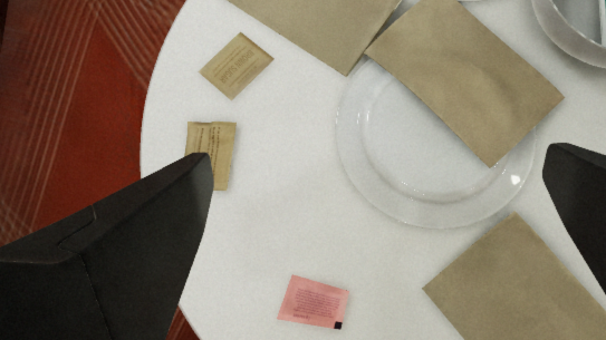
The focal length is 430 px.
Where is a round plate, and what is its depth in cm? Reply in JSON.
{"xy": [432, 184], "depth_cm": 39.0}
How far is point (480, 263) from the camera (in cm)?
37.9
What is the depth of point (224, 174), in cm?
41.5
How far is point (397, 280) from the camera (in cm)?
38.5
